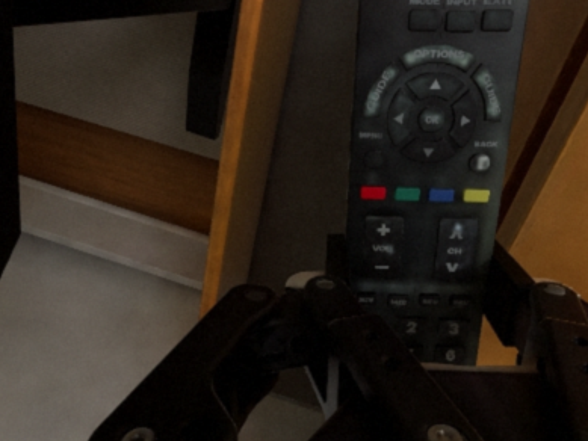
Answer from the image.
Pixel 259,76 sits 49.6 cm from the camera.
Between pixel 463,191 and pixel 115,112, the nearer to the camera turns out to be pixel 463,191.
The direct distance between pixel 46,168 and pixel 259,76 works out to 93.3 cm.
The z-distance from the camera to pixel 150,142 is 109.2 cm.
